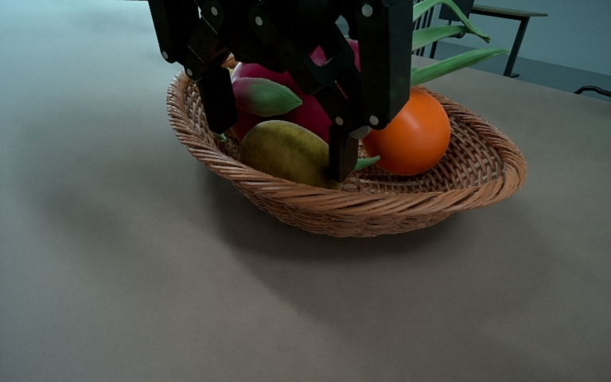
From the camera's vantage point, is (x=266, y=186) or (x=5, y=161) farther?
(x=5, y=161)

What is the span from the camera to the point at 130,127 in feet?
1.342

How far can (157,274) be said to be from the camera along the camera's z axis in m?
0.225

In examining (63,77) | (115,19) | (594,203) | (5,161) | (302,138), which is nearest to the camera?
(302,138)

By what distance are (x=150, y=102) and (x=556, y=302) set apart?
456 mm

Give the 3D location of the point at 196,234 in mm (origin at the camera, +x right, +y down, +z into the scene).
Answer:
(-72, 29, 261)

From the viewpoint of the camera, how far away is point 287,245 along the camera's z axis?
260 mm

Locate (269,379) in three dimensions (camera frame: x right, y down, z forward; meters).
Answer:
(-0.016, 0.083, 0.175)

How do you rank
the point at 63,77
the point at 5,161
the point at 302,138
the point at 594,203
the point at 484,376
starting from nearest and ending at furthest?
1. the point at 484,376
2. the point at 302,138
3. the point at 5,161
4. the point at 594,203
5. the point at 63,77

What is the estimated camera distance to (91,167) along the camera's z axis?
0.328 meters

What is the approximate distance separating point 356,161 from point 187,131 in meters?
0.105

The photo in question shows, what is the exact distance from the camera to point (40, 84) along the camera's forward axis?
1.656ft

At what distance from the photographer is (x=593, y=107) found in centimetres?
67.4

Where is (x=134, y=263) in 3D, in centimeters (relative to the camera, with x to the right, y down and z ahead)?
(-10.0, 4.3, 23.1)

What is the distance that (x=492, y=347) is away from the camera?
20.2cm

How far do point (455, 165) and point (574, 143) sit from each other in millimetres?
286

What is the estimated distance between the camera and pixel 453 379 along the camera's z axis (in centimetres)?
18.3

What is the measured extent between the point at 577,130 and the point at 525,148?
0.491 ft

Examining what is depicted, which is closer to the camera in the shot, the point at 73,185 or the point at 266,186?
the point at 266,186

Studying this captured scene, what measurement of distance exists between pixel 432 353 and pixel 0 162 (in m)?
0.349

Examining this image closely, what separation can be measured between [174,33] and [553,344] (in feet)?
0.876

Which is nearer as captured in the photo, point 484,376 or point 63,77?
point 484,376

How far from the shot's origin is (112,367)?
0.173 m
